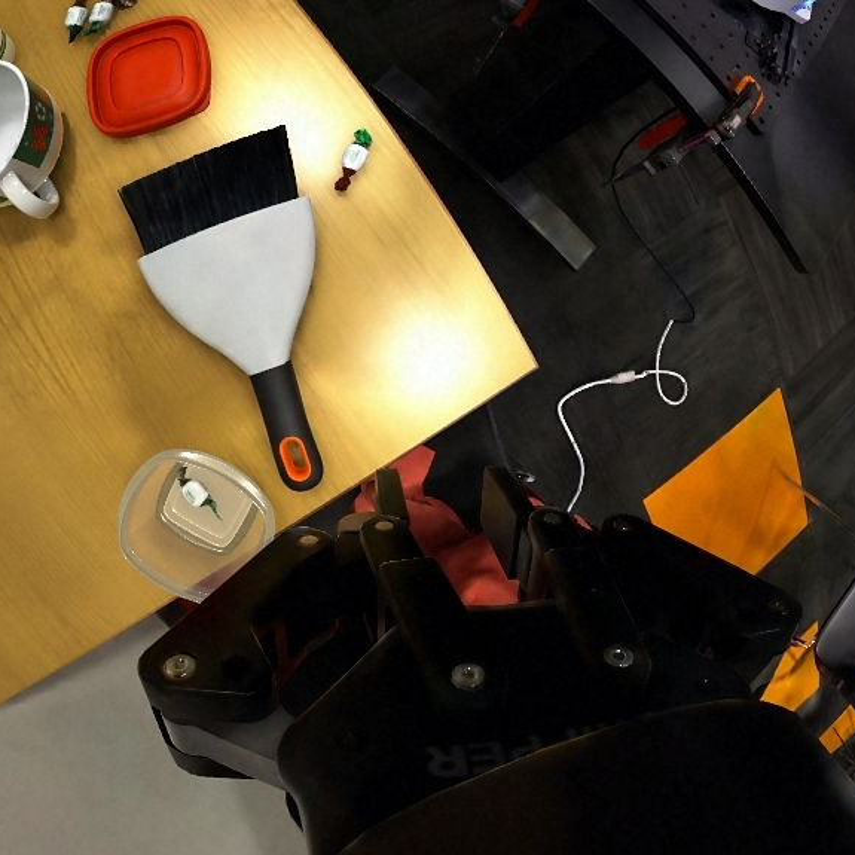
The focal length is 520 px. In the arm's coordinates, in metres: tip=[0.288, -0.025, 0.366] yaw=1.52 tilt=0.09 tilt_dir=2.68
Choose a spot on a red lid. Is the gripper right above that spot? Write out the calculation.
Red lid: at (131, 69)
Spot straight below the gripper: (372, 379)
Gap right in the picture ≈ -0.214 m
Gap up in the picture ≈ 0.285 m
Picture right, in the arm's axes = (cos(yaw), sin(yaw)) = (cos(1.52), sin(1.52)) = (0.051, 0.999)
Picture up, in the arm's axes = (-sin(yaw), cos(yaw)) = (-0.999, 0.051)
Move = gap right * picture right + gap up * picture up = -0.214 * (0.051, 0.999) + 0.285 * (-0.999, 0.051) = (-0.296, -0.199) m
Goal = tip + move = (0.288, -0.025) + (-0.296, -0.199) = (-0.008, -0.224) m
Length of the move = sqrt((-0.296)^2 + (-0.199)^2) = 0.357 m
Lined up (within 0.02 m)? 0.357 >= 0.02, so no
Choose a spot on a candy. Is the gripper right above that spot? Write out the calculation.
Candy: at (353, 164)
Spot straight below the gripper: (372, 379)
Gap right in the picture ≈ -0.017 m
Gap up in the picture ≈ 0.177 m
Picture right, in the arm's axes = (cos(yaw), sin(yaw)) = (cos(1.52), sin(1.52)) = (0.051, 0.999)
Picture up, in the arm's axes = (-sin(yaw), cos(yaw)) = (-0.999, 0.051)
Move = gap right * picture right + gap up * picture up = -0.017 * (0.051, 0.999) + 0.177 * (-0.999, 0.051) = (-0.178, -0.008) m
Goal = tip + move = (0.288, -0.025) + (-0.178, -0.008) = (0.110, -0.033) m
Length of the move = sqrt((-0.178)^2 + (-0.008)^2) = 0.178 m
Lined up (within 0.02 m)? 0.178 >= 0.02, so no
